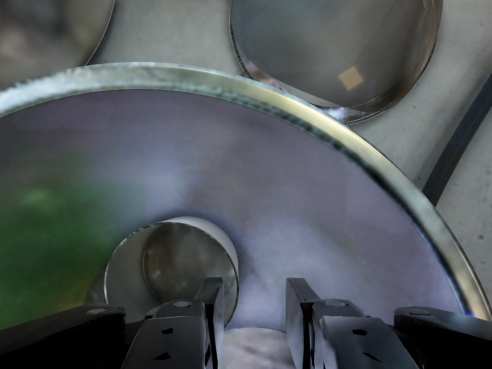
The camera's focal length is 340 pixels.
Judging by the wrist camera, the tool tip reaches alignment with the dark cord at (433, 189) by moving up.
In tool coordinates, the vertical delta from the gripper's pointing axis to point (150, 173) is 5.0cm up.
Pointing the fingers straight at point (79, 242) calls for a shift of 8.0cm to the left and 1.9cm up.
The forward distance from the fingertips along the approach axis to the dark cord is 2.3cm.
